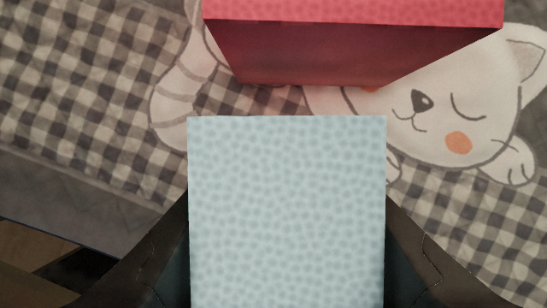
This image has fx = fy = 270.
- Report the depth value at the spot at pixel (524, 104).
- Measured from the camera, the spot at pixel (524, 104) is 19.2 cm away.
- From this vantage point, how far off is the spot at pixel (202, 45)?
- The camera is separated from the spot at pixel (202, 45) by 19.0 cm.
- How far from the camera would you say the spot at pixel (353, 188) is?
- In this image, the depth of the spot at pixel (353, 188) is roughly 8.1 cm.
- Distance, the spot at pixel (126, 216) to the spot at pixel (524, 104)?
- The Euclidean distance from the spot at pixel (126, 216) to the spot at pixel (524, 104) measures 29.6 cm.
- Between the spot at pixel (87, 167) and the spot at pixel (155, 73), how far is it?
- The Euclidean distance from the spot at pixel (155, 73) to the spot at pixel (87, 167) measures 8.4 cm.
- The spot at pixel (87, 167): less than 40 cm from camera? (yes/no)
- Yes
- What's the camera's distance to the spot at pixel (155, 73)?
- The spot at pixel (155, 73) sits 19.0 cm from the camera.
